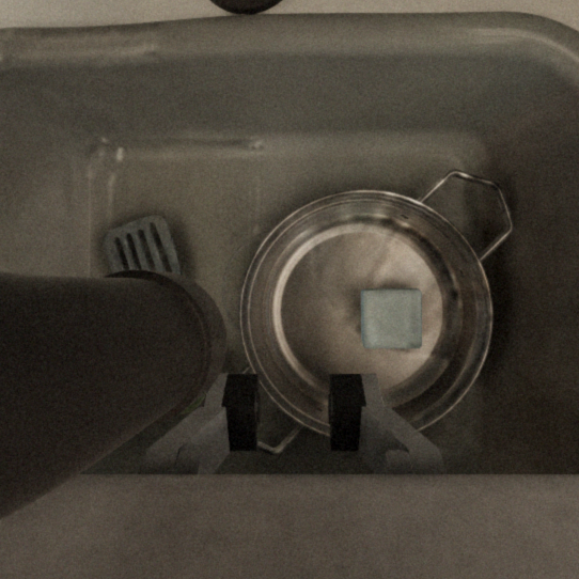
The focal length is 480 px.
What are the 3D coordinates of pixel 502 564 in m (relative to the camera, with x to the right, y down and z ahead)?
(0.038, 0.049, 0.085)

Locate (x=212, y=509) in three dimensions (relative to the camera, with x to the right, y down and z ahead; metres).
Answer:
(-0.015, 0.044, 0.096)

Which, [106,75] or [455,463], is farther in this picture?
[455,463]

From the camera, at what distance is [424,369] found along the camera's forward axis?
0.216 metres

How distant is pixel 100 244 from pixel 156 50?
0.349 ft

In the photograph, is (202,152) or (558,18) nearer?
(558,18)

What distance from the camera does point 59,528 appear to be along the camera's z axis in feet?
0.305

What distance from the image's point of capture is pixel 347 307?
0.723 ft

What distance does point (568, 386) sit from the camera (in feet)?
0.517

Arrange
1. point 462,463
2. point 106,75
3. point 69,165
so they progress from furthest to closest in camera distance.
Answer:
point 69,165, point 462,463, point 106,75

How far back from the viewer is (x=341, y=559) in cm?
8.7

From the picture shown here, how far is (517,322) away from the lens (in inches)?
7.32

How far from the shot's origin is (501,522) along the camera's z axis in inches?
3.63

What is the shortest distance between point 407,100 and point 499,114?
0.036m

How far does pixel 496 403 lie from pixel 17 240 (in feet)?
0.694

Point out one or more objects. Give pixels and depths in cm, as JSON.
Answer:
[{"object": "pale blue cube", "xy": [402, 317], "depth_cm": 19.3}, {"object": "slotted spatula", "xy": [167, 241], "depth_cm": 22.4}]

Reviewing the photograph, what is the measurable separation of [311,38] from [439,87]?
5.1 cm

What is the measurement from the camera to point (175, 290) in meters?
0.079
